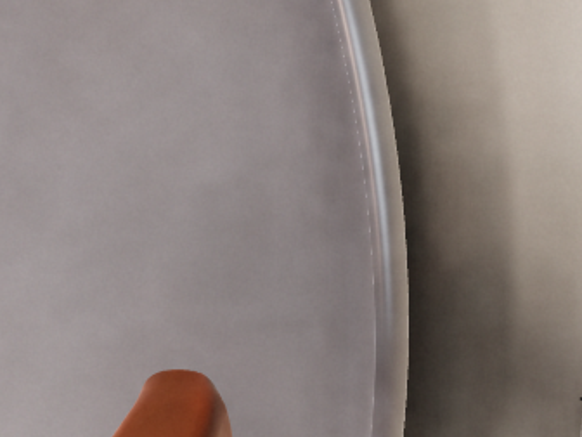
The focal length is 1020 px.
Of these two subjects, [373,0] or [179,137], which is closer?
[373,0]

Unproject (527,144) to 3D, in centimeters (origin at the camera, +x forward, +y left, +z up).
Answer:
(11.8, -2.7, 0.8)

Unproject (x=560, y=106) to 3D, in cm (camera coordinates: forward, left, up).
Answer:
(11.4, -3.0, 1.2)

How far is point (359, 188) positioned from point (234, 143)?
1.01 inches

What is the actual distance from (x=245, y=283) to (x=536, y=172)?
51mm

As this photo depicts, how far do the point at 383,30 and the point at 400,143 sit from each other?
14mm

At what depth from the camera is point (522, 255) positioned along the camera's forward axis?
12.2 cm

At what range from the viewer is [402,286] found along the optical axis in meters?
0.113

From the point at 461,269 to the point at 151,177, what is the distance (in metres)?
0.055

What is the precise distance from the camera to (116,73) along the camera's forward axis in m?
0.159

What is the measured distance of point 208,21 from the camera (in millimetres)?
143

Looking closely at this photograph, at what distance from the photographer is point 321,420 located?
14.7cm

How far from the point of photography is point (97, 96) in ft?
0.538

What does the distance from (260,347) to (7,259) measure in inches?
2.58

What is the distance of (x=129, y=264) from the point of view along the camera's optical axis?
0.557 ft

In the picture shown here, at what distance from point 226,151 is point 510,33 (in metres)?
0.048

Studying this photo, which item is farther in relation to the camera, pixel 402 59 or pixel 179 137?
pixel 179 137

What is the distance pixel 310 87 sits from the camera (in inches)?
5.25

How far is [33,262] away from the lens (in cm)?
18.9

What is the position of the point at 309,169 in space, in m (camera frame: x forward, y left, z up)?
(0.138, -0.002, 0.007)
